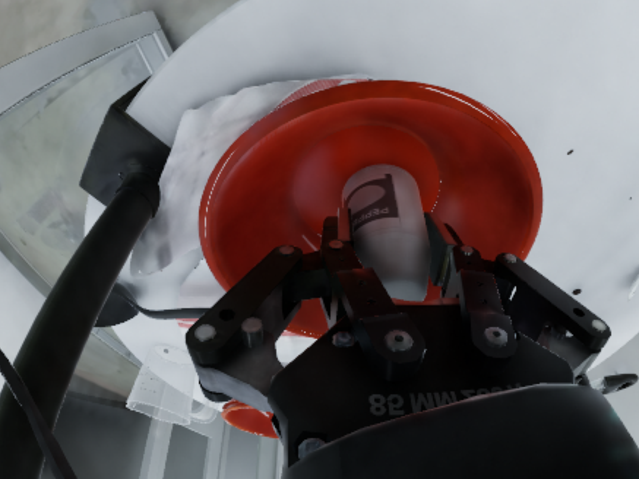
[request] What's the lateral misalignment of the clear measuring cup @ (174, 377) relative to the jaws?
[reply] 211 mm left
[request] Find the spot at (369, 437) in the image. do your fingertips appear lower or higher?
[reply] higher
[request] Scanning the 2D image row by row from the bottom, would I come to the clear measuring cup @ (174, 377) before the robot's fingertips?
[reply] yes
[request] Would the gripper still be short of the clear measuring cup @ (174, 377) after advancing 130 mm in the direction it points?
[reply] no
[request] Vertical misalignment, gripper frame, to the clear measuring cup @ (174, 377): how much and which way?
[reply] 237 mm down
